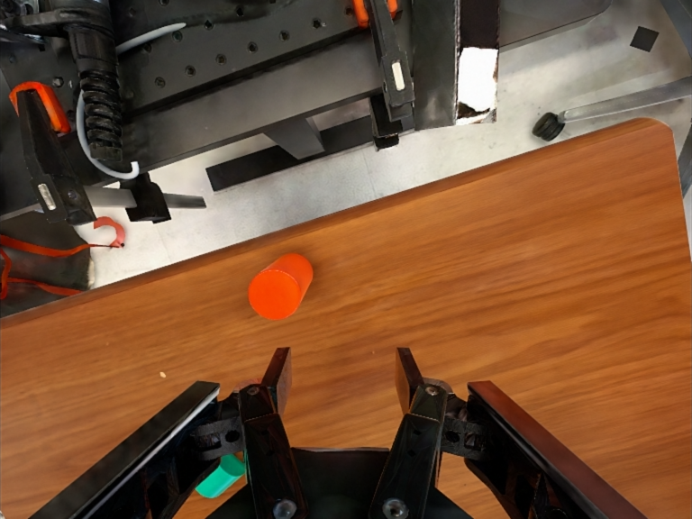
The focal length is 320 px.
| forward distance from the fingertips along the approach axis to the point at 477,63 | 9.8 cm |
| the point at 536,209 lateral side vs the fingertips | Right |
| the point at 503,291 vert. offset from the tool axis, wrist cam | Up 1.8 cm |
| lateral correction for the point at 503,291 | Right |
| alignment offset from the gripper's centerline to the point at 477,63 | Right 9.8 cm, up 18.4 cm |
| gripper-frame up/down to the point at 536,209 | Up 7.9 cm |
